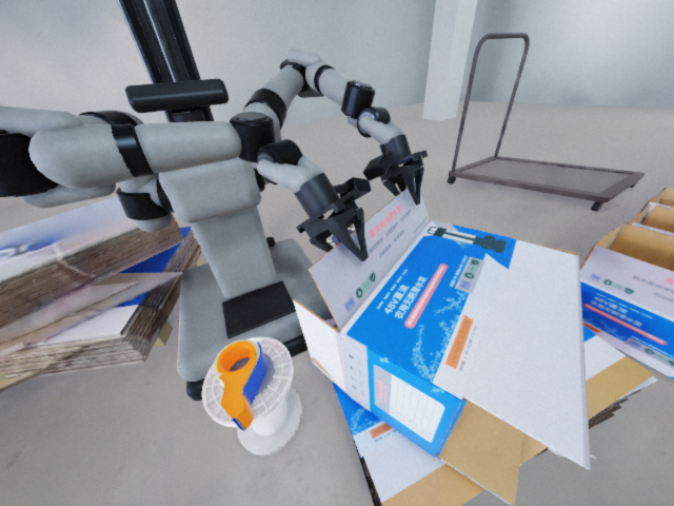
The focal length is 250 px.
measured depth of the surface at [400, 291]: 43.2cm
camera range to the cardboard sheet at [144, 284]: 84.6cm
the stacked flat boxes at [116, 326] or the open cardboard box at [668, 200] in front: the stacked flat boxes
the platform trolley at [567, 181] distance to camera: 160.4cm
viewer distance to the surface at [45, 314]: 75.2cm
